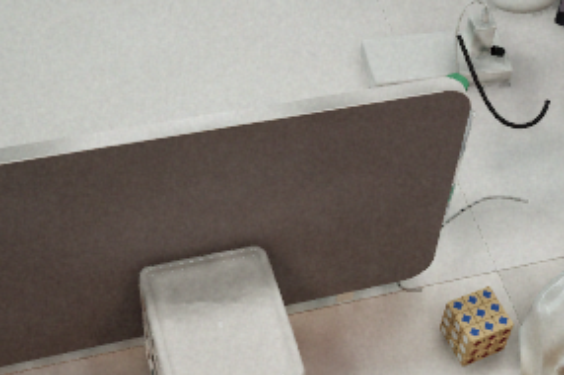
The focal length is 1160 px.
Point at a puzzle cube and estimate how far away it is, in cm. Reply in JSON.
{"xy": [460, 324], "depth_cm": 131.4}
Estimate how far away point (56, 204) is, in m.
1.060
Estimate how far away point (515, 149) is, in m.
1.550
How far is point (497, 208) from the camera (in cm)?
149.0
